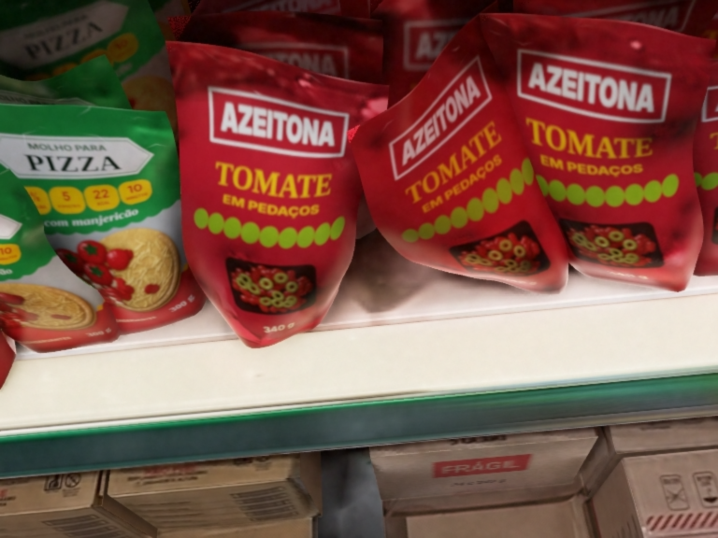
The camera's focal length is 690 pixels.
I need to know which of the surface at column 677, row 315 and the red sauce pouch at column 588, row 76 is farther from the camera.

surface at column 677, row 315

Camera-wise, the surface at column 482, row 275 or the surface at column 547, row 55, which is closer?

surface at column 547, row 55

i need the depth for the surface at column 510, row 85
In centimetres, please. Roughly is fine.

36

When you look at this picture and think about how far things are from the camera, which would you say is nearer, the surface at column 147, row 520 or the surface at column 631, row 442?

surface at column 631, row 442

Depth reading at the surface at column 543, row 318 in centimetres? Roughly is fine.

43

